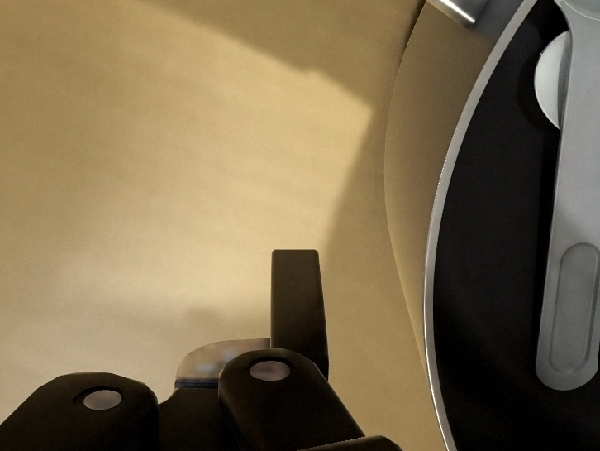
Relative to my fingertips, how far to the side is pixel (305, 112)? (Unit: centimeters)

2.3cm to the left

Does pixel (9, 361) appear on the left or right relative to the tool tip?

Left

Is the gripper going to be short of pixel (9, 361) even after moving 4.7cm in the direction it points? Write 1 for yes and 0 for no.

1

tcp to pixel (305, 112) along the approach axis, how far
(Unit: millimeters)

~114mm

